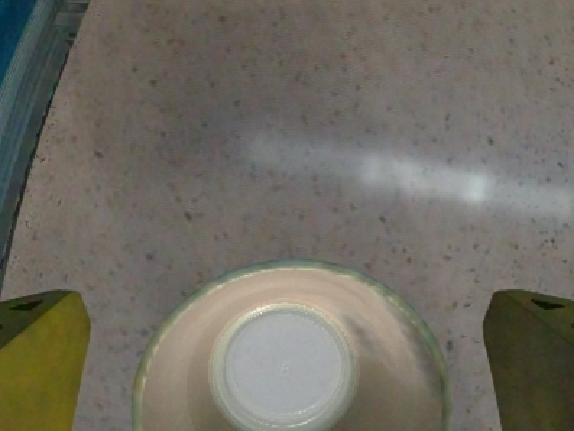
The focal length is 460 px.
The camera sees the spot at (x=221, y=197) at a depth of 21.4 cm.
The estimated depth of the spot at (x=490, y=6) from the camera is 24.0 cm.
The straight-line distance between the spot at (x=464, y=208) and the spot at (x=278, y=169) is 9.3 cm.
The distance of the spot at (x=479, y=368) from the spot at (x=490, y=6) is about 20.3 cm.
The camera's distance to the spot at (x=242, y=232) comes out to 21.0 cm.
